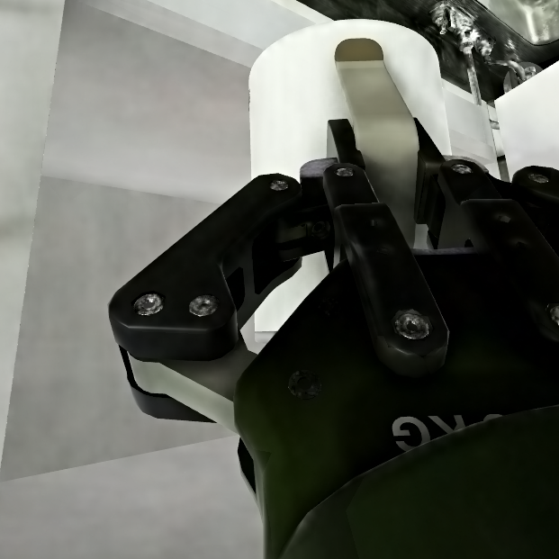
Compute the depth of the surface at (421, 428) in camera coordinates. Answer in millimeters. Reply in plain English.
In this image, the depth of the surface at (421, 428) is roughly 72 mm.
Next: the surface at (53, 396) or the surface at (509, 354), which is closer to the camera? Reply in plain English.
Between the surface at (53, 396) and the surface at (509, 354), the one that comes first in depth is the surface at (509, 354).
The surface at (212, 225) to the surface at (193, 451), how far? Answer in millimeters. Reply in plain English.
The surface at (212, 225) and the surface at (193, 451) sit about 473 mm from each other.
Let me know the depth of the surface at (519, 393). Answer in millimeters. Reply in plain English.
The surface at (519, 393) is at a depth of 76 mm.
